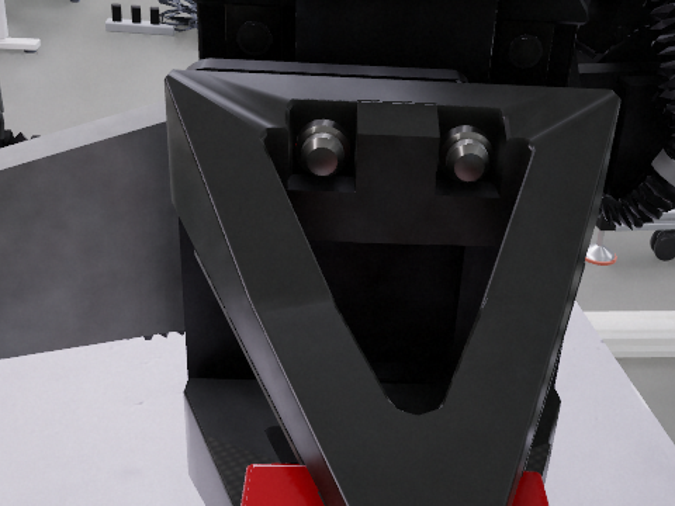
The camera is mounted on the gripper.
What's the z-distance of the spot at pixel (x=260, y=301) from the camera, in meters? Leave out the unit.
0.103
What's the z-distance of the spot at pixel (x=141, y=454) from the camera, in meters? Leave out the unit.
0.347
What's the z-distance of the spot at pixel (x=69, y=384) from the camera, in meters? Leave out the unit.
0.384
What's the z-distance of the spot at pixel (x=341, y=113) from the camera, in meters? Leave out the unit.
0.128
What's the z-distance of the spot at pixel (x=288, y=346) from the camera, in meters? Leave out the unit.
0.097
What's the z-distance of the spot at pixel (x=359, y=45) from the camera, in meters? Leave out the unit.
0.137
